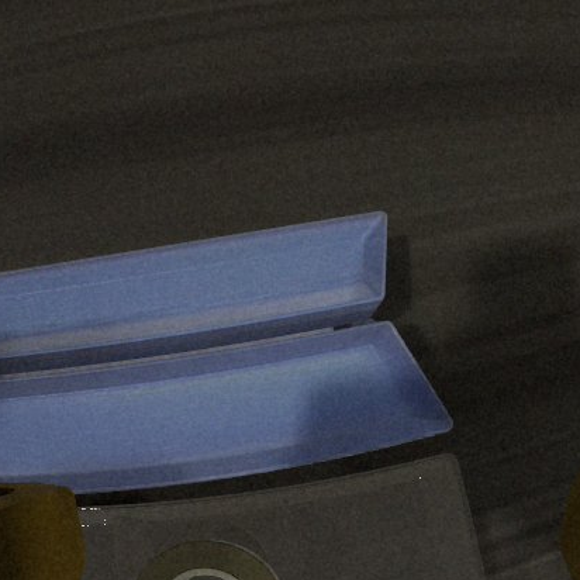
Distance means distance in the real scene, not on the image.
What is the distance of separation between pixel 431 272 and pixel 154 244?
166 millimetres

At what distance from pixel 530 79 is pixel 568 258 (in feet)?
0.561

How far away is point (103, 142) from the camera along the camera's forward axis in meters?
0.352

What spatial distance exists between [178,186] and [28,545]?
0.301m

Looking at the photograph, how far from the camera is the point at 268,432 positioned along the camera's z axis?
209mm

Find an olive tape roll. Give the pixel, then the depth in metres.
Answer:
(171,575), 0.169 metres

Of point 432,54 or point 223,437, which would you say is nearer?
point 223,437

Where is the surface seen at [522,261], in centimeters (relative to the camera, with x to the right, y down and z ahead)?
(14.4, -1.5, 31.0)

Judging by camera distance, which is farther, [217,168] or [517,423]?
[217,168]

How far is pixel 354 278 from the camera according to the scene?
0.786 feet

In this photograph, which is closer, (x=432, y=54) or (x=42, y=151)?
(x=42, y=151)

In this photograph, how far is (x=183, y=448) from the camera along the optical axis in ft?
0.676

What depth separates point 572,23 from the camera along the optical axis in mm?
428

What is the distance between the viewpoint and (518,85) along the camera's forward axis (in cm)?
38.2

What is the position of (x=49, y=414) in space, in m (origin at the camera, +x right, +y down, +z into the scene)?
(-0.102, 0.056, 0.210)

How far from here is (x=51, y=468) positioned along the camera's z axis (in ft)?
0.656

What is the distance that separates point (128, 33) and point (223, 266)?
0.291 metres

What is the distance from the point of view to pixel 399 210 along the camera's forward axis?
0.326 metres
